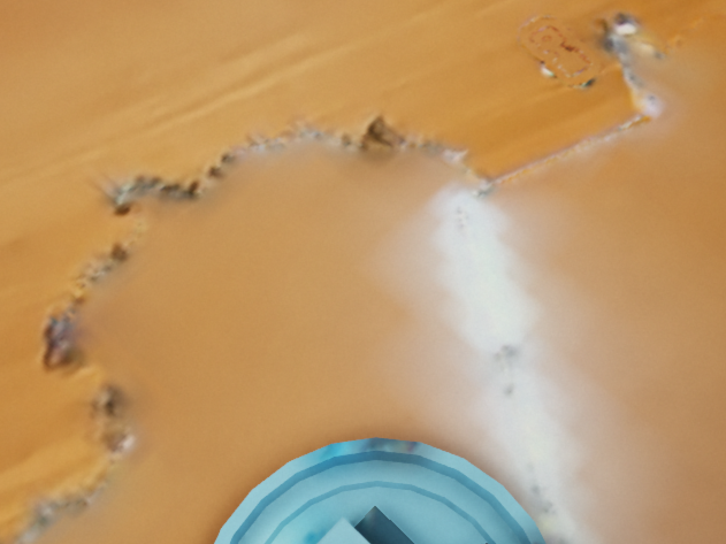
Along the viewing direction, how far away is the spot at <530, 542>?
~22.4 centimeters
Along the viewing direction, how far away is the spot at <333, 489>?
~23.4 centimeters
Along the viewing direction, how far away is the spot at <396, 500>?
~23.5 centimeters
Along the viewing direction, how far away is the spot at <426, 468>?
~23.7 centimeters
Along the viewing direction, how far away is the spot at <418, 446>?
~23.5 centimeters
